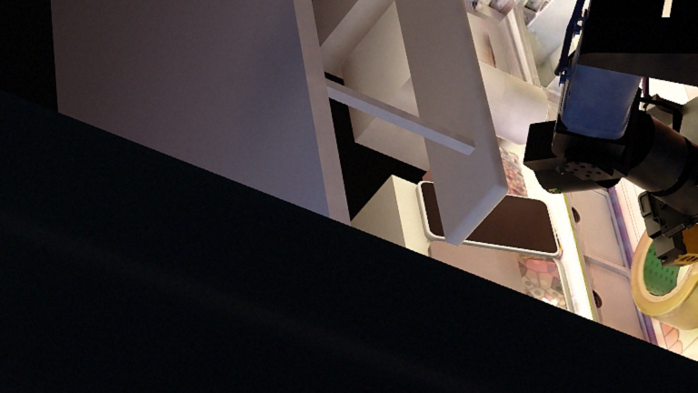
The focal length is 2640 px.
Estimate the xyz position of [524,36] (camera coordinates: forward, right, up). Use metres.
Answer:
(2.762, 0.184, 0.167)

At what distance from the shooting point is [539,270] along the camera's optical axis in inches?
99.78

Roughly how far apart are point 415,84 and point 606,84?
1.295 ft

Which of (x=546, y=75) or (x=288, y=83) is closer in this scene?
(x=288, y=83)

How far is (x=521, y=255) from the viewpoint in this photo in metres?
2.542

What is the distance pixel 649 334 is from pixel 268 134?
1.741 feet

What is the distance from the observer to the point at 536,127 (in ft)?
7.413

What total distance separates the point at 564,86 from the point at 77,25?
65.7 centimetres

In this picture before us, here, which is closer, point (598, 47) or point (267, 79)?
point (598, 47)

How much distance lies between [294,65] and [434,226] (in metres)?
0.397

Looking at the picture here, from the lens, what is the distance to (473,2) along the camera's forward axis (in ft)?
9.451

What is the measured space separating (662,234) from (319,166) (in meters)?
0.385

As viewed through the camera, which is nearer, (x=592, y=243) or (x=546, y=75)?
(x=592, y=243)

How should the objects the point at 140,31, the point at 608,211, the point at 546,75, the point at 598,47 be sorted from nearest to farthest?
the point at 598,47 < the point at 140,31 < the point at 608,211 < the point at 546,75

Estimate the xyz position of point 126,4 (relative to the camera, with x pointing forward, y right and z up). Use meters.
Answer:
(2.533, -0.214, 0.185)

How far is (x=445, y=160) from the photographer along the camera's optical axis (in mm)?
2322

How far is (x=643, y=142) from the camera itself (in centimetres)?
219.6

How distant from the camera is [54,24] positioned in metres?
2.677

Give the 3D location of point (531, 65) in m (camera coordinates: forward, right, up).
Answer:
(2.732, 0.189, 0.135)

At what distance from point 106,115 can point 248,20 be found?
25.4 cm

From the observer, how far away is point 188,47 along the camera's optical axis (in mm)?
2375

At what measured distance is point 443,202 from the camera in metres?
2.302

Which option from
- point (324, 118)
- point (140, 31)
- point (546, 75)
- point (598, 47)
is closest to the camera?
point (598, 47)
